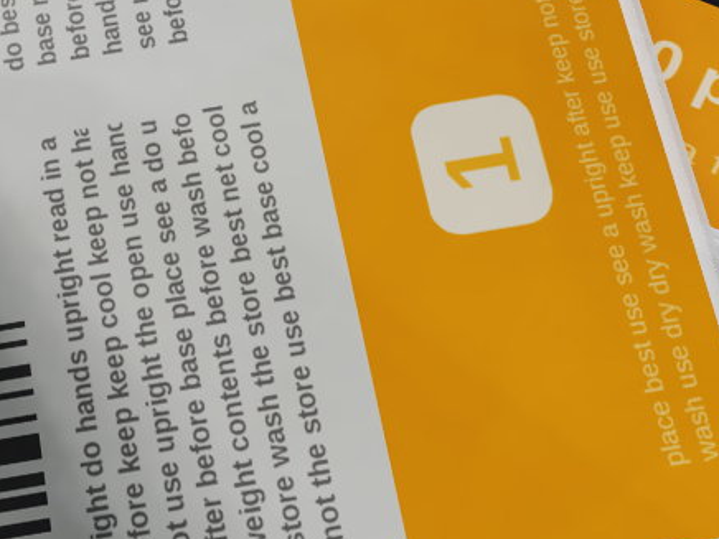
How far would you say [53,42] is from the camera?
0.090 m

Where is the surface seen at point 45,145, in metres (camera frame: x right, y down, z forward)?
(-0.021, -0.008, 0.088)

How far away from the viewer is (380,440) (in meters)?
0.085

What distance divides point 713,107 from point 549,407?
4.6 centimetres

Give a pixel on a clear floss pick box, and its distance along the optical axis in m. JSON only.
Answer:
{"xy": [220, 223], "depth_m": 0.087}

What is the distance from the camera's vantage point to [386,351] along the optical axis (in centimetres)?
8.6

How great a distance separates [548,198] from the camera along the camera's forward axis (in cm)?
9.0

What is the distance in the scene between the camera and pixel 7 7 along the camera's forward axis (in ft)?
0.295

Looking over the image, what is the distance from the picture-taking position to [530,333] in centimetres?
8.8

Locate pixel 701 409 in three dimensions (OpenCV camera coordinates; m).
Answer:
(0.021, 0.008, 0.087)

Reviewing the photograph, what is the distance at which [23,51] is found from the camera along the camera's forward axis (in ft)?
0.293

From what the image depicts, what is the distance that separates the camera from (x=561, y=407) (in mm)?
86
